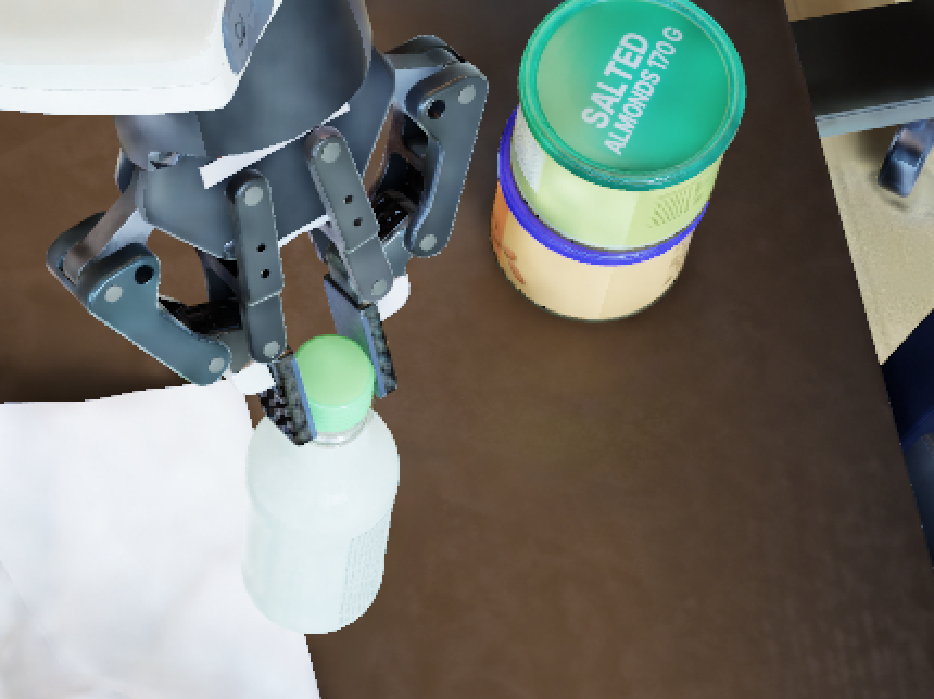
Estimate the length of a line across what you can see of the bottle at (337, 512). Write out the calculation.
Physical span ≈ 4.7 cm
Opposite edges: (245, 510), (390, 514)
Apparent span = sqrt((390 - 245)^2 + (514 - 510)^2) = 145 px
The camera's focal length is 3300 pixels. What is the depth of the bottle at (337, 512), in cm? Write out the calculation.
Distance from the camera = focal length * physical span / apparent span = 3300 * 4.7 / 145 = 107.0 cm
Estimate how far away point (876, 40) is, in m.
2.159
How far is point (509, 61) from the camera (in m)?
1.422
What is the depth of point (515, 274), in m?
1.373
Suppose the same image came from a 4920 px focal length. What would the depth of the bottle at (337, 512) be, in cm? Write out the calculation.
Distance from the camera = focal length * physical span / apparent span = 4920 * 4.7 / 145 = 159.5 cm
